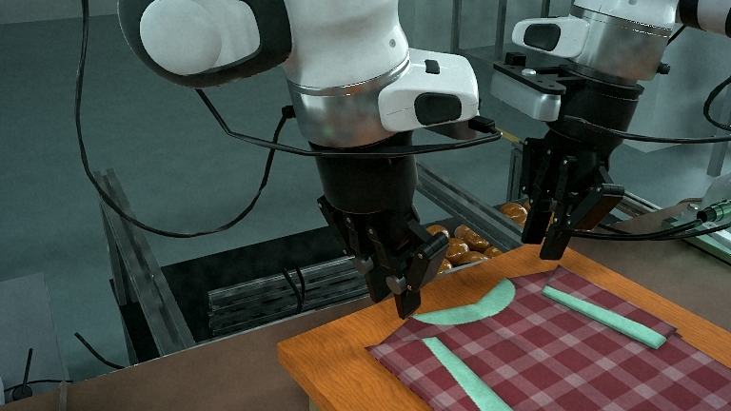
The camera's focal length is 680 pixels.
**Question:** Please estimate how far the point at column 409, row 78 lies from the point at column 479, row 312. Answer in mm. Reply in plain English.
**Answer:** Straight-line distance, the point at column 409, row 78 to the point at column 479, row 312: 291 millimeters.

**Question:** Of the point at column 270, row 238 and the point at column 356, row 303, which one is farther from the camera? Use a full sentence.
**Answer:** Between the point at column 356, row 303 and the point at column 270, row 238, the object deeper in the scene is the point at column 270, row 238.

**Question:** Which has the larger depth value, the point at column 479, row 312 or the point at column 208, row 248? Use a full sentence.
**Answer:** From the camera's viewpoint, the farther of the point at column 479, row 312 and the point at column 208, row 248 is the point at column 208, row 248.

**Question:** Estimate, in the real 3D scene, the distance from the point at column 208, row 248 to the point at column 345, row 360. Answer in mm. Use a full sentence.
**Answer:** A string stretched from the point at column 208, row 248 to the point at column 345, row 360 would measure 1958 millimeters.

**Question:** Would the point at column 345, row 360 be farther from the viewpoint than the point at column 409, row 78? (Y/N)
**Answer:** Y

